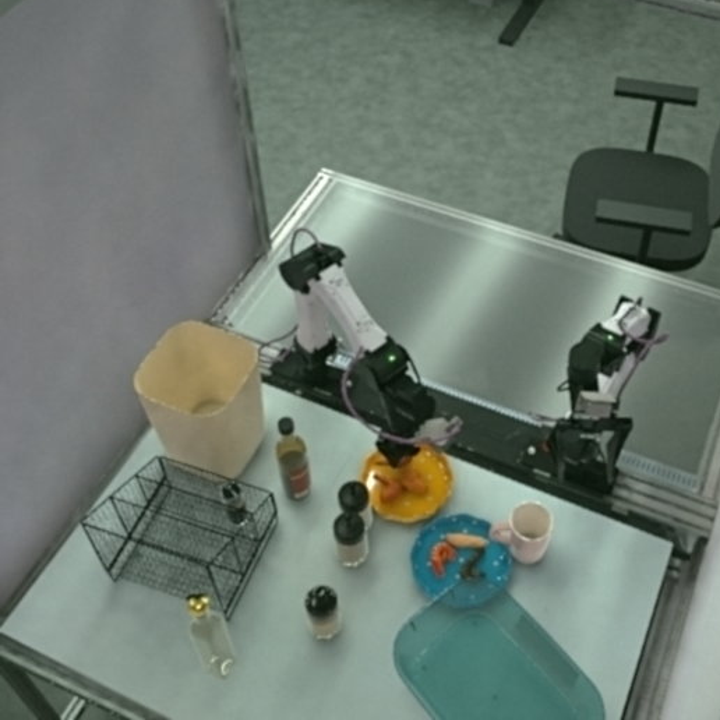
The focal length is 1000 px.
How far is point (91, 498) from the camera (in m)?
2.122
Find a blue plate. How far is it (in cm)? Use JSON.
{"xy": [429, 537], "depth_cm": 200.6}
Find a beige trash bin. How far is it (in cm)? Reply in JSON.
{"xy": [203, 366], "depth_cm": 214.2}
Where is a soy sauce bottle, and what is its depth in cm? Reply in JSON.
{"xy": [293, 447], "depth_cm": 194.0}
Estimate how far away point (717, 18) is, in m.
1.600
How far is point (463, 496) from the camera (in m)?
2.082
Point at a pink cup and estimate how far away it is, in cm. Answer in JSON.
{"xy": [526, 530], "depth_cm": 201.4}
